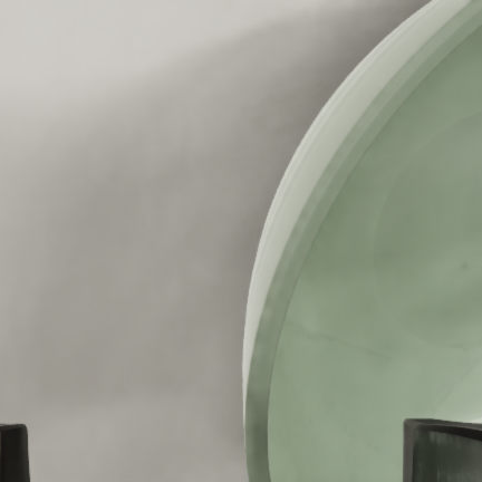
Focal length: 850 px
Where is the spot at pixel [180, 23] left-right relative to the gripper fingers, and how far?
left by 0.7cm
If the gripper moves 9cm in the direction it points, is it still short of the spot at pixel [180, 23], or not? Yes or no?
no
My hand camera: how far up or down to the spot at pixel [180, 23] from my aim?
up by 5.5cm
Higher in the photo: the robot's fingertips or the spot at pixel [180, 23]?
the spot at pixel [180, 23]
